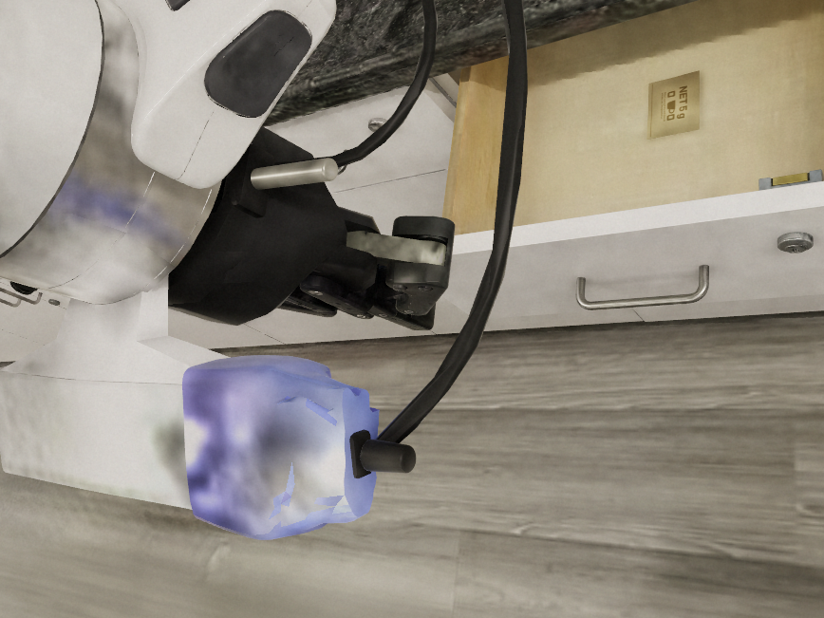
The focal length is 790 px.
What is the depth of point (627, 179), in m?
0.734
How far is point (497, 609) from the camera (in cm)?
139.9
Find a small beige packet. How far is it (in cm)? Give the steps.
Position in the image: (674, 104)
Edge pixels: (648, 104), (699, 104)
Apparent size = 699 − 648 = 51 px
Physical size ≈ 4.6 cm
Depth = focal length × physical size ÷ apparent size = 790 × 4.6 ÷ 51 = 71.3 cm
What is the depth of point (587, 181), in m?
0.759
